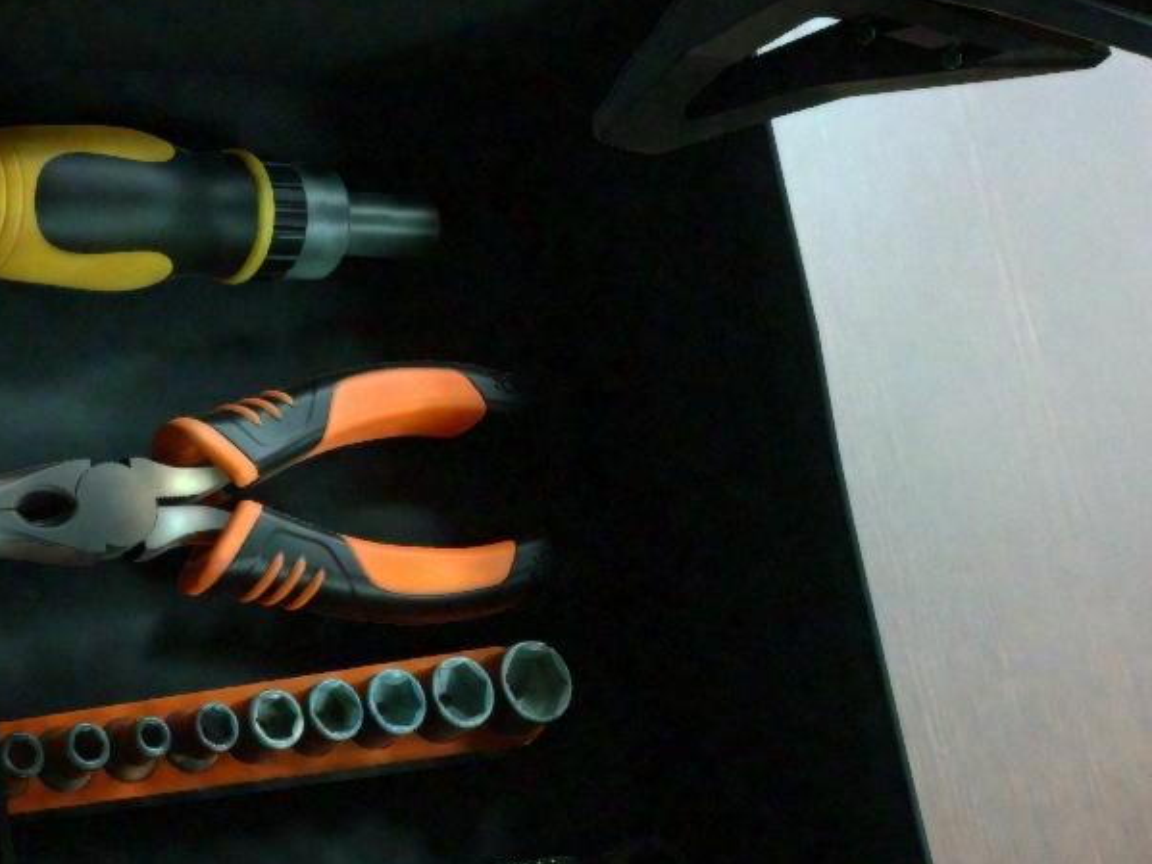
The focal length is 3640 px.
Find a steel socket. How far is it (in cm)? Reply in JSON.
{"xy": [449, 716], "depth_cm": 66.5}
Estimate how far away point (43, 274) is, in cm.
65.9
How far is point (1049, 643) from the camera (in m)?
0.783
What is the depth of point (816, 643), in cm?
66.7
